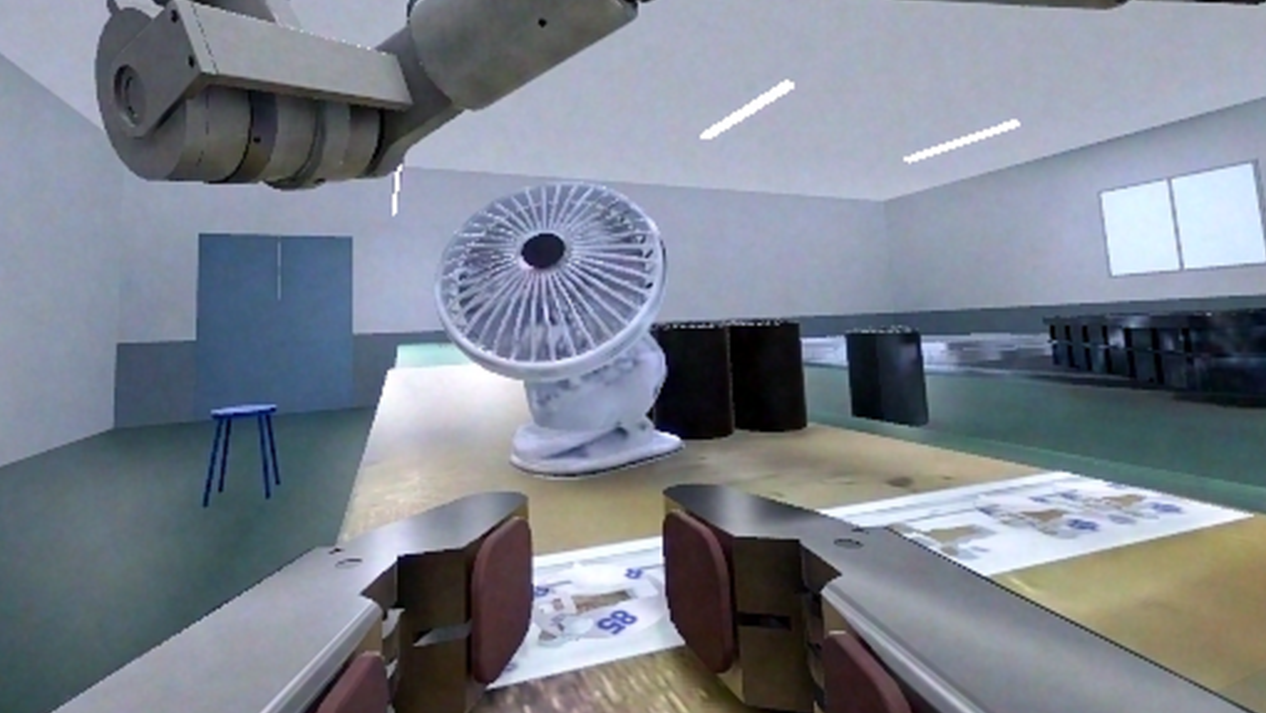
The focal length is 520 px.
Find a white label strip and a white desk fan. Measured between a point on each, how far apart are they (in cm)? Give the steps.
White label strip: pixel (949, 508), depth ≈ 21.6 cm
White desk fan: pixel (534, 269), depth ≈ 30.3 cm
Difference across the image ≈ 20.7 cm
Depth difference = 30.3 - 21.6 = 8.7 cm
Straight-line distance = sqrt(difference across the image^2 + depth difference^2) = sqrt(20.7^2 + 8.7^2) = 22.5 cm
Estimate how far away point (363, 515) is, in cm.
24.6
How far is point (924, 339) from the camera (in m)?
1.178
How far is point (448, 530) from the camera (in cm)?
12.2
